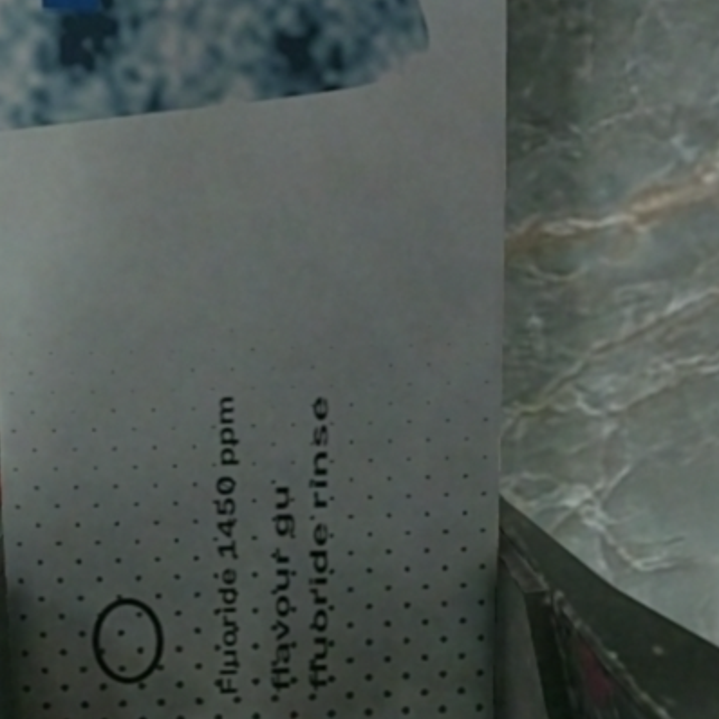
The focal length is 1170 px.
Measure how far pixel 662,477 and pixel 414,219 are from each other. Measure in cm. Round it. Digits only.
11
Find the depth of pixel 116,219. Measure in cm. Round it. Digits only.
10
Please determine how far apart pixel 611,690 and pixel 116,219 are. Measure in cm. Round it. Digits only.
6
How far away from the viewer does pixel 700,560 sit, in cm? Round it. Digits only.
20
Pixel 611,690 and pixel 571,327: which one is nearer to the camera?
pixel 611,690
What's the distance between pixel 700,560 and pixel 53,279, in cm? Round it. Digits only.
14
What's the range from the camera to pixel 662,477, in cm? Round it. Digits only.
20
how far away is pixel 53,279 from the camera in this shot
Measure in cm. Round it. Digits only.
10
